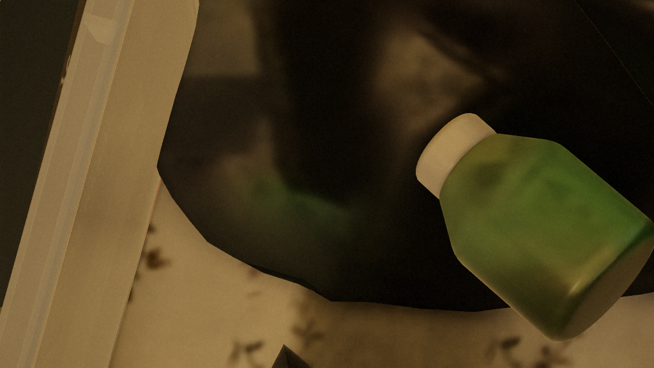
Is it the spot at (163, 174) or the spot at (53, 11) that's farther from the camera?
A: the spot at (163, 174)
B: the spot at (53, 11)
A
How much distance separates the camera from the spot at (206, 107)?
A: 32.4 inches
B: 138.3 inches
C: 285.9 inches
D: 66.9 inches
A
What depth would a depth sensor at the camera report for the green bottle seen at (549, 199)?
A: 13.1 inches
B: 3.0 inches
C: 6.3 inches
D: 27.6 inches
D
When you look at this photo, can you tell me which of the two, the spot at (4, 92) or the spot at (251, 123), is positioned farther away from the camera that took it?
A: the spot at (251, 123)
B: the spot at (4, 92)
A
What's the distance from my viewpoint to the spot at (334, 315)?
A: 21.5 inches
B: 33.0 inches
B
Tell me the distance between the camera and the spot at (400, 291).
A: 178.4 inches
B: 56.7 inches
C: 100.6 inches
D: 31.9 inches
D
